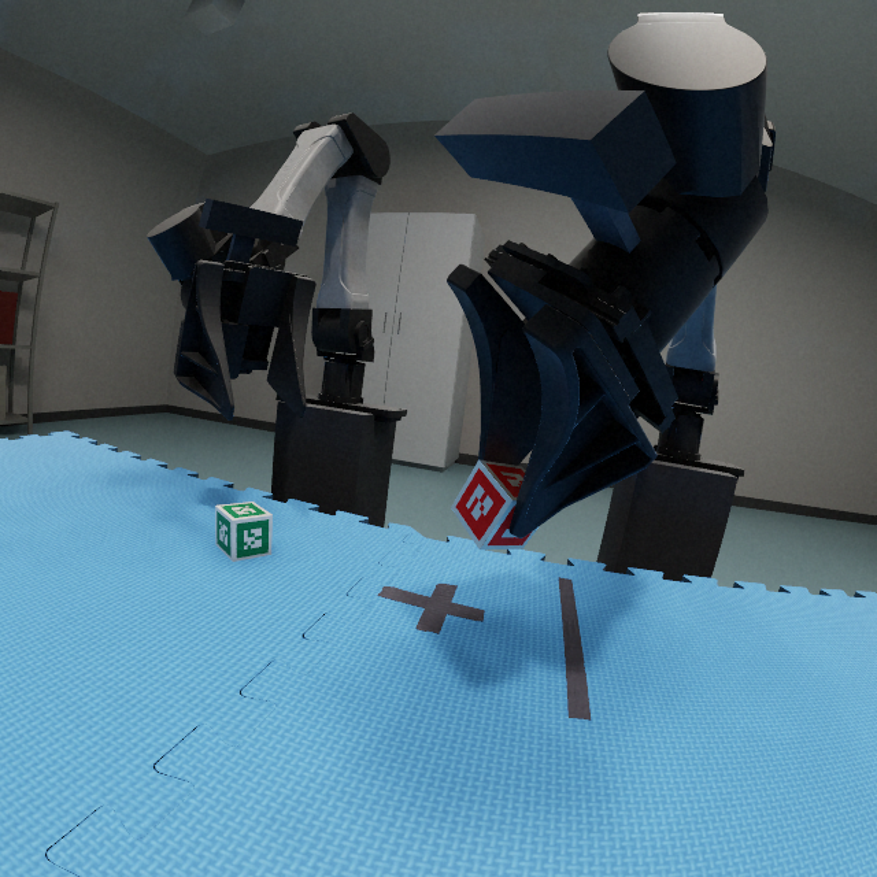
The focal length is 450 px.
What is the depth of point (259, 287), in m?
0.34
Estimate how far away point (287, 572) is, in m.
0.29
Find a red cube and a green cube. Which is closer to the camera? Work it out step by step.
Red cube: at (493, 502), depth ≈ 21.3 cm
Green cube: at (244, 524), depth ≈ 28.7 cm
Depths: 21.3 < 28.7
Closer: red cube
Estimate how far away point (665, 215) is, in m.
0.15
